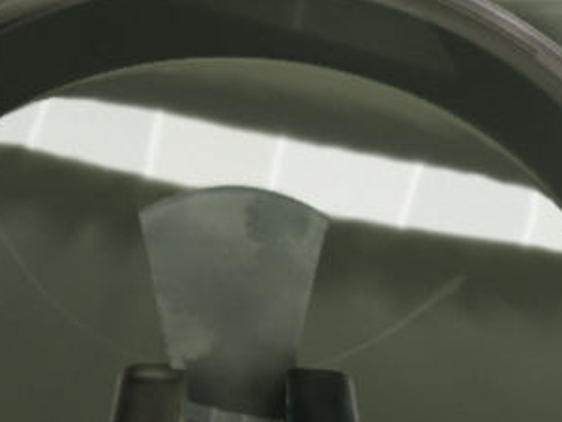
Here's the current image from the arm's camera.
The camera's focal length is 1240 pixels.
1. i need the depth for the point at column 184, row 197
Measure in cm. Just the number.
12.7
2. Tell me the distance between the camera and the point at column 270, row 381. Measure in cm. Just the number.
12.7
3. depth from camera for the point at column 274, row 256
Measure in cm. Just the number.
12.7
